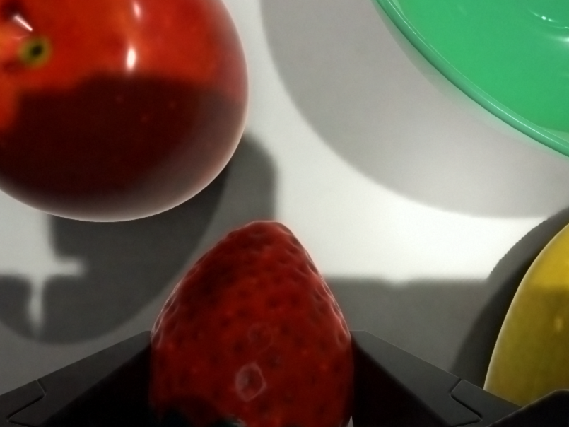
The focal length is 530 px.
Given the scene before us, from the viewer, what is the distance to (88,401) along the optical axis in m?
0.08

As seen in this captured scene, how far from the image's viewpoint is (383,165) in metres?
0.17

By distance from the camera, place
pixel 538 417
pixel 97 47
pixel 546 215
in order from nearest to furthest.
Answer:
pixel 538 417 → pixel 97 47 → pixel 546 215

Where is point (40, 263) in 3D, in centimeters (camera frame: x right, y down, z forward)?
(-8.5, 1.7, 18.5)

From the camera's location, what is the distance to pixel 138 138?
0.11 m

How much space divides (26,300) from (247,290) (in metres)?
0.12

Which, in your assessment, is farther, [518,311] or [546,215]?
[546,215]

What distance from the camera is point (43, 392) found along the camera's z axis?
0.247ft

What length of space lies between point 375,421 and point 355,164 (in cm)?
9.8

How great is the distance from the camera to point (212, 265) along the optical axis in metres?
0.10

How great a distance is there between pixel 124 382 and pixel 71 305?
107mm

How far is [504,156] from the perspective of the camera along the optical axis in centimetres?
17.0

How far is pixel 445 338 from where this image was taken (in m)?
0.17

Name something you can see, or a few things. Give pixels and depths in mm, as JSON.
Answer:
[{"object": "red round fruit", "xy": [160, 76], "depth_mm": 111}, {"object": "small red fruit", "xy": [214, 367], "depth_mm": 91}]

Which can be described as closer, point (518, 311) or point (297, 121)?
point (518, 311)

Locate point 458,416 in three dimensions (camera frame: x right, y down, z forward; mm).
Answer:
(22, 25, 68)

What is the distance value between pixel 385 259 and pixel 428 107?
0.05 m

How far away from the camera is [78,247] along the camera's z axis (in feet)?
0.60
